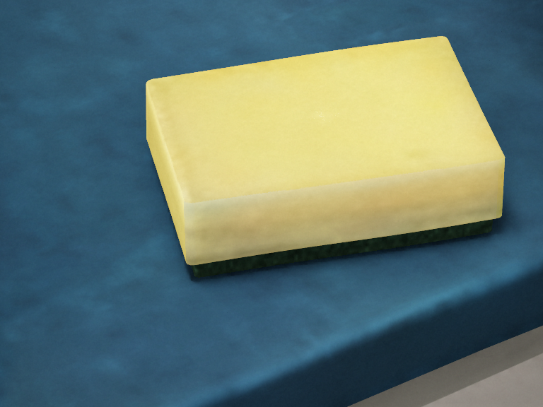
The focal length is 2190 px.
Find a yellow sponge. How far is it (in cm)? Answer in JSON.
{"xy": [422, 162], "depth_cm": 65.1}
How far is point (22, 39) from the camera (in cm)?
75.1
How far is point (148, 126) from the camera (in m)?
0.689
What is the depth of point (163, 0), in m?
0.771
